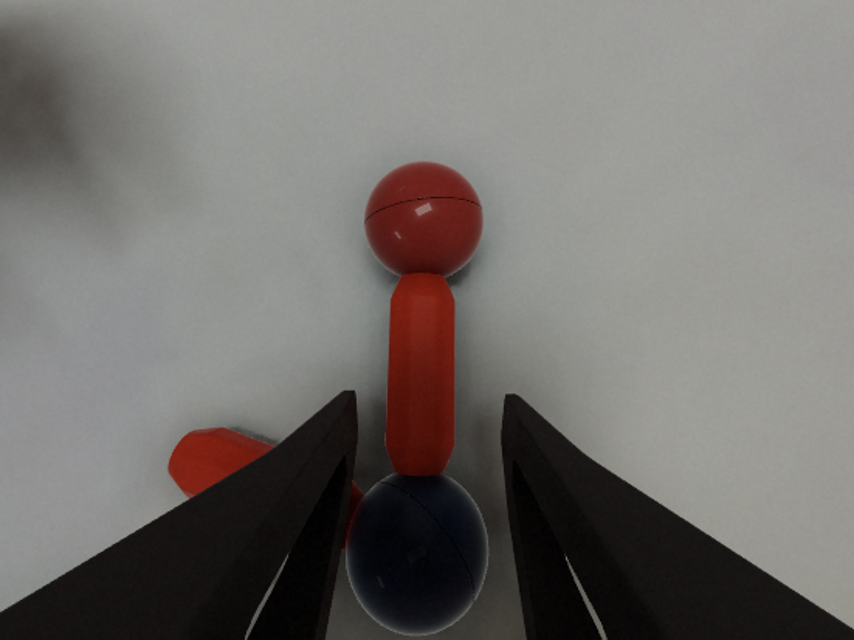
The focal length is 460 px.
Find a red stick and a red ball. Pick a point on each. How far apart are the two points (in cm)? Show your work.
Red stick: pixel (422, 326), depth ≈ 11.9 cm
Red ball: pixel (400, 216), depth ≈ 11.9 cm
Offset in the image plane ≈ 2.9 cm
Depth offset = 11.9 - 11.9 = 0.0 cm
Total distance = sqrt(offset in the image plane^2 + depth offset^2) = sqrt(2.9^2 + 0.0^2) = 2.9 cm
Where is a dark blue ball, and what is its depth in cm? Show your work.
Pixel: (434, 566)
Opposite edges: (345, 553), (487, 553)
Apparent span = 487 - 345 = 142 px
Physical span ≈ 3.3 cm
Depth = focal length * physical span / apparent span = 460 * 3.3 / 142 = 10.7 cm
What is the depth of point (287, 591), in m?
0.083
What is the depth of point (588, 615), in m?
0.080
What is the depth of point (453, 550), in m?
0.100
